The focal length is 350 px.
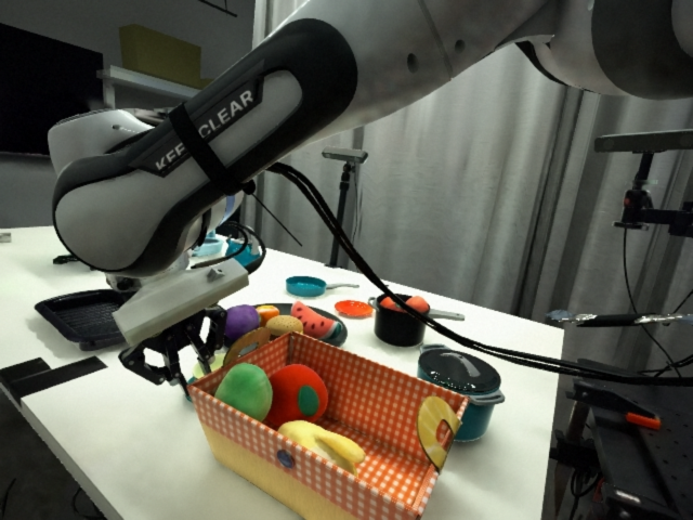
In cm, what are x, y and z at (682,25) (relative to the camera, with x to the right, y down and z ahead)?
(16.0, -11.2, 16.8)

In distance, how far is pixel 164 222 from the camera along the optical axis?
25.0 centimetres

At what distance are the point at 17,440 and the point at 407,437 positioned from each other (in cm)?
164.1

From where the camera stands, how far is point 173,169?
236 millimetres

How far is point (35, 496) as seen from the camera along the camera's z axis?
44.08 inches

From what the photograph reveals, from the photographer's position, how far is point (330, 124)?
0.785ft

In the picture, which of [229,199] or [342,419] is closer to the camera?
[229,199]

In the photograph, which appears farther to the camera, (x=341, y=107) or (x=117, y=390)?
(x=117, y=390)

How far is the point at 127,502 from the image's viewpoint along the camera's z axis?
0.349m

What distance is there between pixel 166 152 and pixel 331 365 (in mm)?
351

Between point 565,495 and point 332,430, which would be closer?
point 332,430

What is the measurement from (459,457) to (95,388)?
512 millimetres

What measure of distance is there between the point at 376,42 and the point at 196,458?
0.453 meters

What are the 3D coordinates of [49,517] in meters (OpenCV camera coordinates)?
(-0.895, 0.774, 1.063)

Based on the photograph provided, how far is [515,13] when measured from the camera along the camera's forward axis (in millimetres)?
229

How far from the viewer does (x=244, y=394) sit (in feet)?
1.219

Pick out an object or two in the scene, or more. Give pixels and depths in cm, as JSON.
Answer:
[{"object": "red plate", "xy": [353, 306], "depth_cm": 91.4}, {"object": "teal frying pan", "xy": [304, 285], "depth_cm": 103.7}, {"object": "black pot", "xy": [395, 327], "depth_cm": 70.6}]

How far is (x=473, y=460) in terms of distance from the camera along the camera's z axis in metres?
0.446
